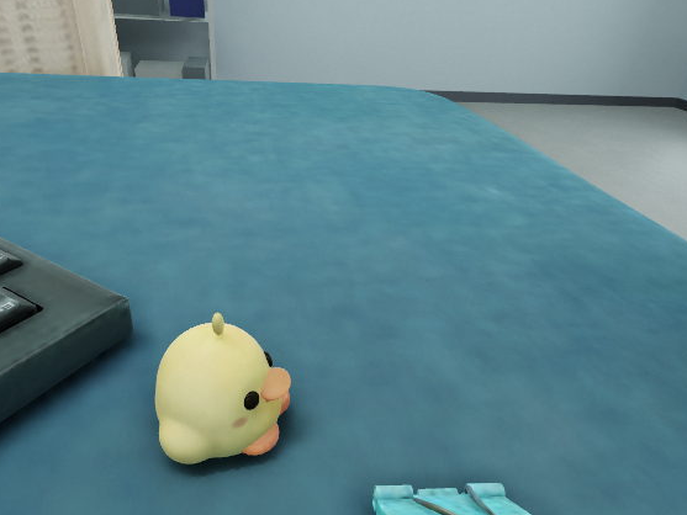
For this photo, is the yellow rubber duck located at (216, 414) or pixel (122, 164) closer to the camera? Use a full sentence.
Answer: Looking at the yellow rubber duck located at (216, 414) and pixel (122, 164), the camera sits closer to the yellow rubber duck located at (216, 414).
distance from camera to pixel (577, 336)? Tell me briefly.
Answer: The depth of pixel (577, 336) is 180 millimetres.
Estimate depth: pixel (612, 259). Tell me briefly.
Answer: Pixel (612, 259) is at a depth of 234 millimetres.
Please report the distance between the lens and pixel (242, 409). Use a full sentence.
Answer: Relative to the camera, pixel (242, 409) sits at a depth of 114 millimetres.
Depth reading at pixel (429, 450)? Tell me briefly.
Answer: Looking through the camera, pixel (429, 450) is about 130 millimetres away.
How far back from the lens is pixel (338, 511)? Tell me briefly.
Answer: Along the camera's viewing axis, pixel (338, 511) is 113 millimetres out.
Give me the range from the camera to pixel (56, 340). Use a full sentence.
Answer: From the viewpoint of this photo, pixel (56, 340) is 127 millimetres away.
